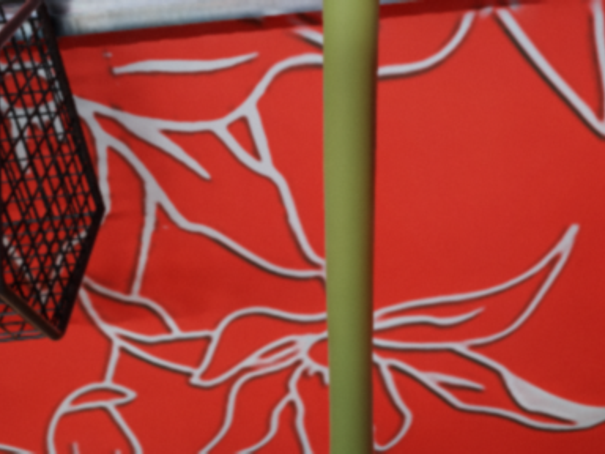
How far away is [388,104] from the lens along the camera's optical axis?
17.17 inches

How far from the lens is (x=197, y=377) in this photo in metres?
0.551

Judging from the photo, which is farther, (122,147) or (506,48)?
(122,147)

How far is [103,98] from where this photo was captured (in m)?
0.442

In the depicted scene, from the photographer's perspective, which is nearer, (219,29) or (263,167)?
(219,29)

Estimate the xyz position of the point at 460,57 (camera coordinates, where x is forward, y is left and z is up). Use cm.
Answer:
(41.9, -8.7, 9.3)

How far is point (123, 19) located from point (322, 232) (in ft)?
0.581

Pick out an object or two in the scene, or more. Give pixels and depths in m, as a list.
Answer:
- black wire basket (19, 19): 0.339 m

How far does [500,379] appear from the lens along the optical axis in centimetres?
54.1

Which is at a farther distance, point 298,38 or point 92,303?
point 92,303

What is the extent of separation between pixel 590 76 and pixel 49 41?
286mm

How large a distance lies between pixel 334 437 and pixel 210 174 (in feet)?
1.321

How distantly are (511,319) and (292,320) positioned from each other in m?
0.148

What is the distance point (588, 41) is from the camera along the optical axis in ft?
1.348

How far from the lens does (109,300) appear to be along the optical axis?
0.520m

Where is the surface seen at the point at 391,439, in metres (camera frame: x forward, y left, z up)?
(0.573, -0.066, -0.158)

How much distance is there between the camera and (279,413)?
56.4 cm

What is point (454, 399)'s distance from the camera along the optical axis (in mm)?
551
